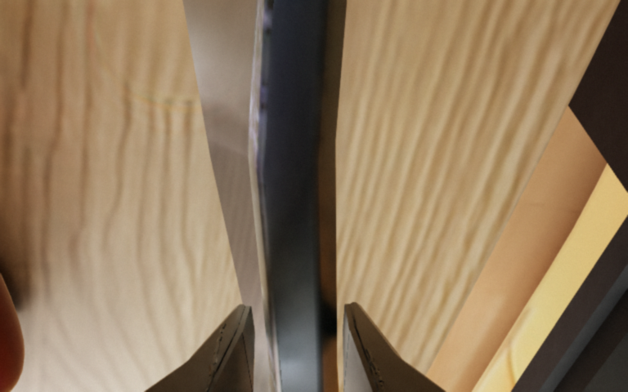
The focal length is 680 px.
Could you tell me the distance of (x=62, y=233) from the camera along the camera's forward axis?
7.62 inches

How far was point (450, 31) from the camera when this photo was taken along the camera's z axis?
160 mm

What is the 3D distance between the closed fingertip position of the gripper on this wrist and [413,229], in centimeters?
6.3

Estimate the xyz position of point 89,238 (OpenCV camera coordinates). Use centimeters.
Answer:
(-6.5, 1.2, 19.5)

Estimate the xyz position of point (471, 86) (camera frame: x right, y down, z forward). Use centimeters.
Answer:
(3.9, -2.7, 16.9)

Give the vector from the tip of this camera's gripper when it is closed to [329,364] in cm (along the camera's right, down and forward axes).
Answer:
(0.7, 1.6, 0.8)

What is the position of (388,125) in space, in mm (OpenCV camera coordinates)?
(19, -18, 175)

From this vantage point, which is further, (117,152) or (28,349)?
(28,349)

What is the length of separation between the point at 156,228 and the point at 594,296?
0.14m

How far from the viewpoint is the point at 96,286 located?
20.6cm

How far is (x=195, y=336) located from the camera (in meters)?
0.22

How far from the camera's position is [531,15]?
15.9 cm

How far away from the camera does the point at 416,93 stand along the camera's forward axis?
170mm

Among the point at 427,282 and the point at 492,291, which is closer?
the point at 427,282

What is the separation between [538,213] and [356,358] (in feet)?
2.21

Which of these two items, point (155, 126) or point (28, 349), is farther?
point (28, 349)

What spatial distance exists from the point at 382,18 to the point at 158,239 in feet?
0.29

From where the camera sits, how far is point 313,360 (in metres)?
0.14

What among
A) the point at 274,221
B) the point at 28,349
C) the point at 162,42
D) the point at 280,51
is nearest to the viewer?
the point at 280,51

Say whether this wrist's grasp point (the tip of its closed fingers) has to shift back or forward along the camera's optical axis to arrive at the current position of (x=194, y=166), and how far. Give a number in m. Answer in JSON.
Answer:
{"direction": "forward", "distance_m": 0.038}

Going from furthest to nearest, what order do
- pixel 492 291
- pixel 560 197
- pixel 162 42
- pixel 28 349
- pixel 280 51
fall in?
pixel 492 291, pixel 560 197, pixel 28 349, pixel 162 42, pixel 280 51

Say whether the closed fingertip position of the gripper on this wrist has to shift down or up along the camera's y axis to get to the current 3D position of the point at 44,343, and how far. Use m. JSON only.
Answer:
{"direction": "down", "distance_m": 0.027}

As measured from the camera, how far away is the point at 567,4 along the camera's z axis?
0.516 feet

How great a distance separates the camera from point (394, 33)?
16.0 cm

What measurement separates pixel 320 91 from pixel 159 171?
0.09 meters

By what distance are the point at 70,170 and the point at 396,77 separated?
3.52 inches

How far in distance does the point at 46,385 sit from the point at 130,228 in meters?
0.08
